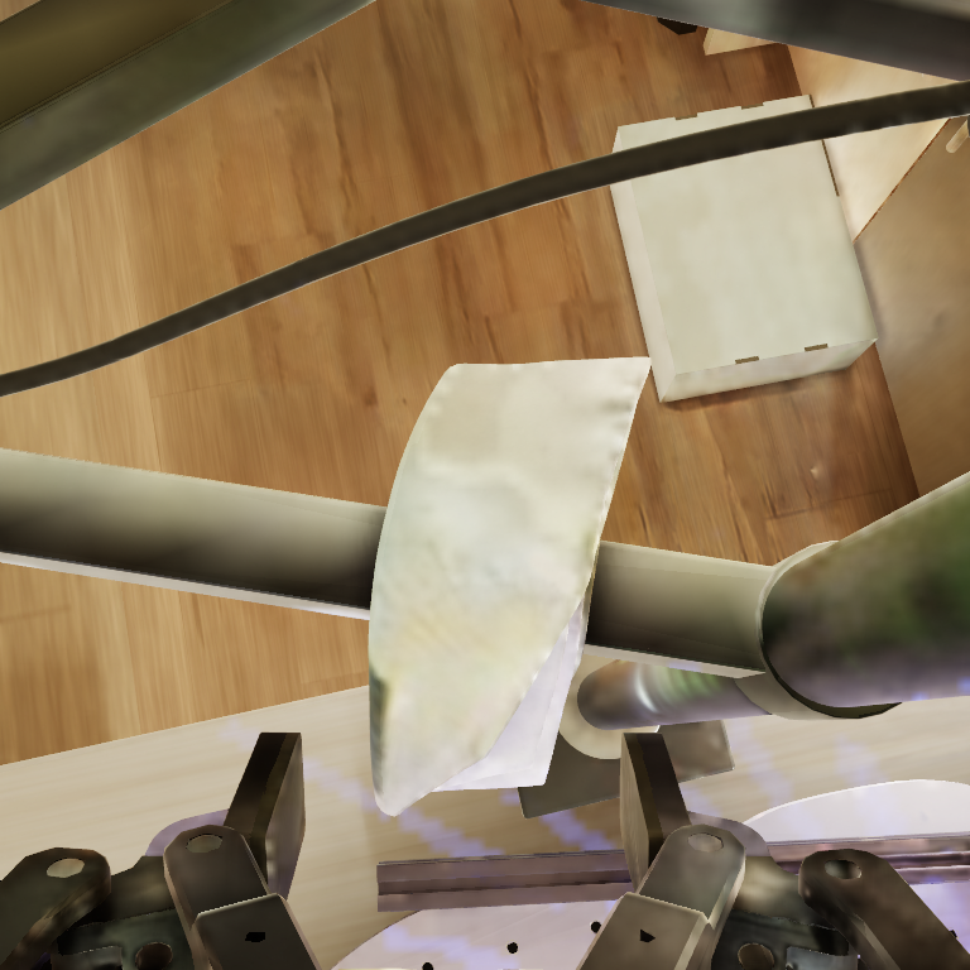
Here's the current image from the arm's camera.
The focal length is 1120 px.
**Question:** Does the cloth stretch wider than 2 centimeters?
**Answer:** Yep

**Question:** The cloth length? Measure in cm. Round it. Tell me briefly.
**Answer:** About 9 centimeters.

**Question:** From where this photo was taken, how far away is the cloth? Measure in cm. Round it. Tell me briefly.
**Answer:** Maybe 20 centimeters.

